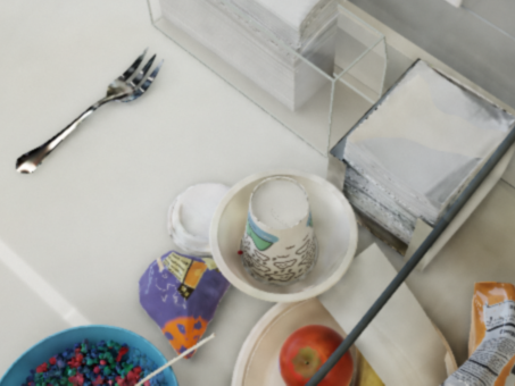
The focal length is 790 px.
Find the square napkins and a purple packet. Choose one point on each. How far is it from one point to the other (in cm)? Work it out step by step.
Square napkins: at (445, 119), depth ≈ 83.5 cm
Purple packet: at (182, 282), depth ≈ 82.3 cm
Difference in the image plane ≈ 32.2 cm
Depth difference = 83.5 - 82.3 = 1.2 cm
Total distance = √(difference in the image plane² + depth difference²) = √(32.2² + 1.2²) = 32.2 cm
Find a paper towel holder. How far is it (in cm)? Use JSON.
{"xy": [363, 50], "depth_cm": 94.3}
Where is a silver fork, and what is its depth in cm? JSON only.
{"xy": [36, 158], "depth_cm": 92.8}
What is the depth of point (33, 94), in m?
0.979
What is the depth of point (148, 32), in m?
1.042
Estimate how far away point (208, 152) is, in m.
0.951
